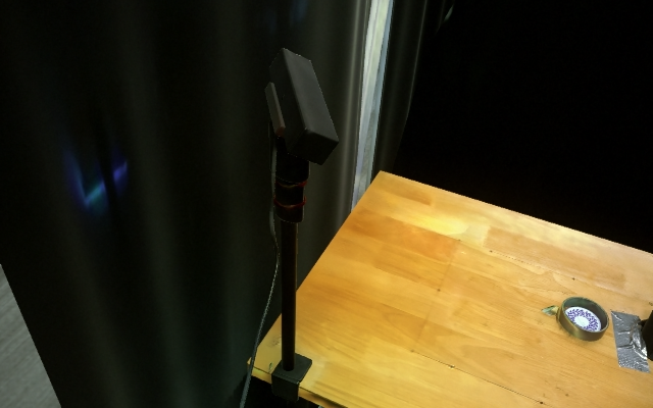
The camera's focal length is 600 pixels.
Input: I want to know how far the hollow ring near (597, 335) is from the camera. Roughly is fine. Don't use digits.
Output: one hundred two centimetres
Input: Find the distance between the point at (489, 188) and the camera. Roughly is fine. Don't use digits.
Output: one hundred sixty-two centimetres
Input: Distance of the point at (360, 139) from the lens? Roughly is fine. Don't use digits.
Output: one hundred seventy-five centimetres
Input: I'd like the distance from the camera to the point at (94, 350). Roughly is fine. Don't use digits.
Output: fifty-eight centimetres
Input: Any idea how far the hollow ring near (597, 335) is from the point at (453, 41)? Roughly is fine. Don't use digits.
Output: seventy centimetres
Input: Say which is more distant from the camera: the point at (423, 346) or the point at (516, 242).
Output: the point at (516, 242)
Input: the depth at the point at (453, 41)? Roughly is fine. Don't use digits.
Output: one hundred thirty-six centimetres
